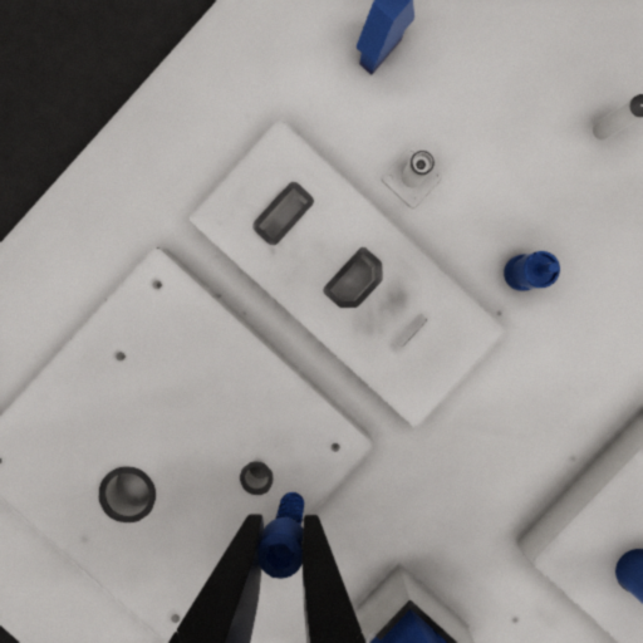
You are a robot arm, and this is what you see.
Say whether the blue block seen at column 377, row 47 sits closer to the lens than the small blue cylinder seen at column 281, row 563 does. No.
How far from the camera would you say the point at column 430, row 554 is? Around 0.161 m.
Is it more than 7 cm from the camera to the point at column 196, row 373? Yes.
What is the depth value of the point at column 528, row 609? Around 0.162 m.
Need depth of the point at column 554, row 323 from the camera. Around 0.158 m.
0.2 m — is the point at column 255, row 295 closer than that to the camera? Yes.
